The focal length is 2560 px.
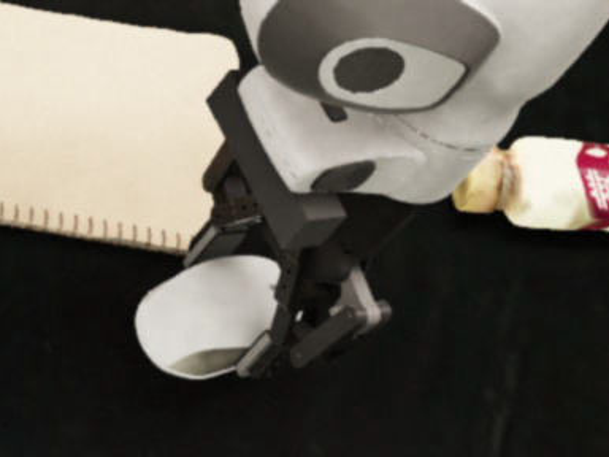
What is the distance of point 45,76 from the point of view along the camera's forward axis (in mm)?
1501

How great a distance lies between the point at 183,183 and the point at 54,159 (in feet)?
0.248

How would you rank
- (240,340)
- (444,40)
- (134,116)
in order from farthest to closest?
(134,116) > (240,340) > (444,40)

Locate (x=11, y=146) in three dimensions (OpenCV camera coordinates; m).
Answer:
(-0.168, -0.047, 1.468)

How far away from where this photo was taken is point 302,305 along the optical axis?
1336 millimetres

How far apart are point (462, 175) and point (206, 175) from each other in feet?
0.577

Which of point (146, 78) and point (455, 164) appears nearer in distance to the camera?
point (455, 164)

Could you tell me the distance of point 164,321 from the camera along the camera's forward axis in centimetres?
136.8

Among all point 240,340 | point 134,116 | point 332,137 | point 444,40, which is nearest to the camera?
point 444,40

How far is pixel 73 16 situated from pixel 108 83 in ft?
0.167

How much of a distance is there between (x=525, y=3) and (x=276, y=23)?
11.5 centimetres

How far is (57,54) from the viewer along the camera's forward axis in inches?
59.51

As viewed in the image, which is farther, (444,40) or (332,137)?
(332,137)

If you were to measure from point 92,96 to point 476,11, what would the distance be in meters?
0.404

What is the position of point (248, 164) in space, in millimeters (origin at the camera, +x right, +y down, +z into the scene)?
(-27, -31, 1248)

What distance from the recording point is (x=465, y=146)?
123.1 centimetres

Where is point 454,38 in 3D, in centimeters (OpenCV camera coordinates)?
(6.7, -8.5, 114.6)

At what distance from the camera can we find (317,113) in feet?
4.010

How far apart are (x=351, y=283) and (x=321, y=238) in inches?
2.77

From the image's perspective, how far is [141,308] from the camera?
4.523 feet

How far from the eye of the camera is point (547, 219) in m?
1.517

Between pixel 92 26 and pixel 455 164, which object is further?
pixel 92 26

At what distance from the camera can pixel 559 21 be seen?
1.169 metres
